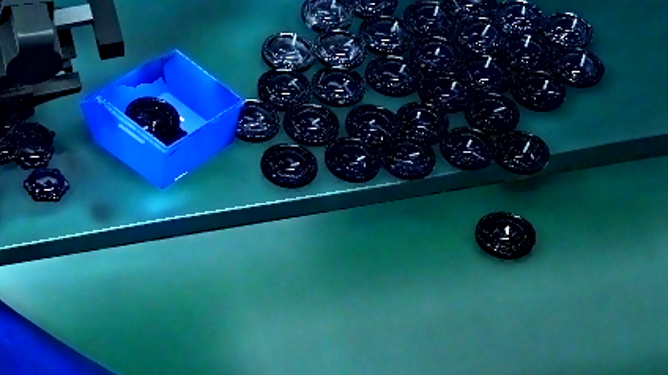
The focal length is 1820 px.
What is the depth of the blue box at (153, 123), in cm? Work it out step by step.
True size: about 14.1 cm
Edges: (110, 152), (218, 80)
Size in the image = sqrt((218 - 110)^2 + (152 - 80)^2) = 130 px
Distance from the camera = focal length * true size / size in the image = 1820 * 14.1 / 130 = 197.4 cm
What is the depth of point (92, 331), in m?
1.860
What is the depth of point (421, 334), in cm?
188.2
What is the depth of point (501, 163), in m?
2.000
